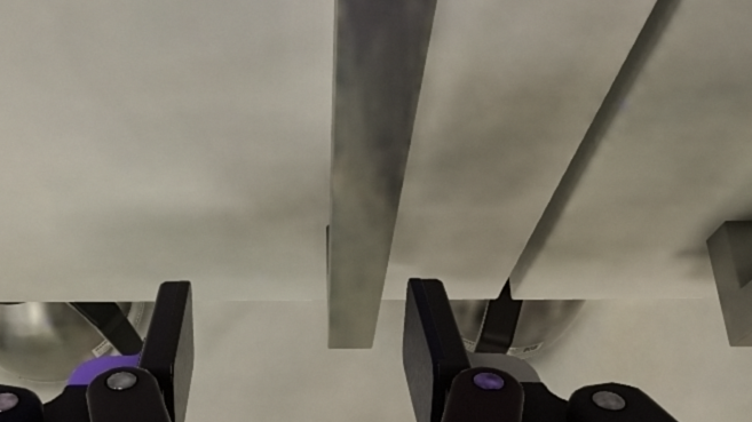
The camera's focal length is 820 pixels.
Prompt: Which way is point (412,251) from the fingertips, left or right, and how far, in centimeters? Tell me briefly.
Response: Close to 3.4cm right.

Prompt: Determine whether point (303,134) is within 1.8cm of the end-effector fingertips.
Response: No.

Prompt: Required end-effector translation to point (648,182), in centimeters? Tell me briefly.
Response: To get to point (648,182): 8.5cm right, 2.1cm up and 2.7cm forward.

